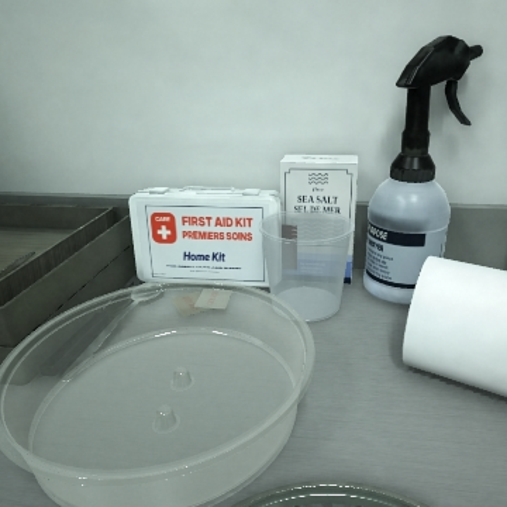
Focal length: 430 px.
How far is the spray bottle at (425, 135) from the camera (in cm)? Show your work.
Actual size ≈ 31.5 cm
Endpoints: (390, 302), (447, 35)
Apparent size = √((447 − 390)² + (302 − 35)²) = 273 px
Distance = focal length × actual size ÷ apparent size = 430 × 31.5 ÷ 273 = 49.6 cm
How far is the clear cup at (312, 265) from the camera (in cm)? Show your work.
Actual size ≈ 9.5 cm
Endpoints: (266, 265), (346, 265)
Apparent size = 346 − 266 = 80 px
Distance = focal length × actual size ÷ apparent size = 430 × 9.5 ÷ 80 = 51.1 cm
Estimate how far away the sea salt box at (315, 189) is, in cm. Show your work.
Actual size ≈ 9.8 cm
Endpoints: (280, 189), (355, 189)
Apparent size = 355 − 280 = 75 px
Distance = focal length × actual size ÷ apparent size = 430 × 9.8 ÷ 75 = 56.2 cm
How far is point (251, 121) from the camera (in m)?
0.607
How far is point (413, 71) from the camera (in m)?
0.474
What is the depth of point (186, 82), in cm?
59.7
